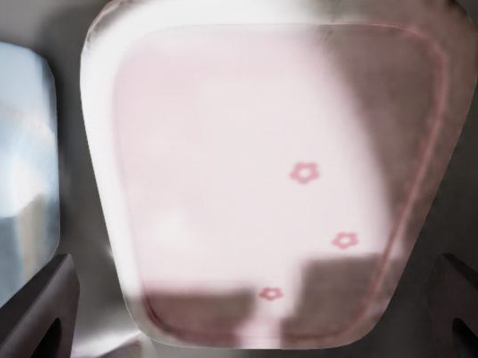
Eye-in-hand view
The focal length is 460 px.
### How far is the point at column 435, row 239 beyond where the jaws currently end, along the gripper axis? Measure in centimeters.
~4.0 cm

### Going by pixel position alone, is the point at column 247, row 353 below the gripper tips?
yes

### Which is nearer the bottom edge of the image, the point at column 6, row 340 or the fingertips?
the point at column 6, row 340

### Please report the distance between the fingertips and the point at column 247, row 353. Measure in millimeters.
~139 mm

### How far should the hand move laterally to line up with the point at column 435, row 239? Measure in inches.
right by 2.8 in

